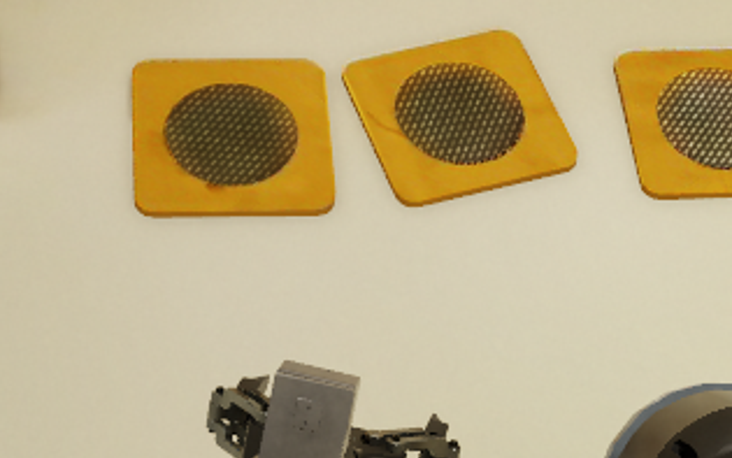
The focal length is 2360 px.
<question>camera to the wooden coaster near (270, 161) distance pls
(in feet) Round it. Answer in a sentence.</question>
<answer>The depth is 6 feet.</answer>
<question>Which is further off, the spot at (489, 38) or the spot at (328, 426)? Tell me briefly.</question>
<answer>The spot at (489, 38), I'd say.</answer>
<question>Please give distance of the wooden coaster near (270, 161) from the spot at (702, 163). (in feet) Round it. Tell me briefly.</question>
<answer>Best guess: 1 foot.</answer>
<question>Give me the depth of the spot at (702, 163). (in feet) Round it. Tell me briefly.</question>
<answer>Depth: 6 feet.</answer>
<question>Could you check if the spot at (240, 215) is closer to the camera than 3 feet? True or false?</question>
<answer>False</answer>
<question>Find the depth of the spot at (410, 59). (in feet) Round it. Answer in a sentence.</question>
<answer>The spot at (410, 59) sits about 6 feet away.</answer>
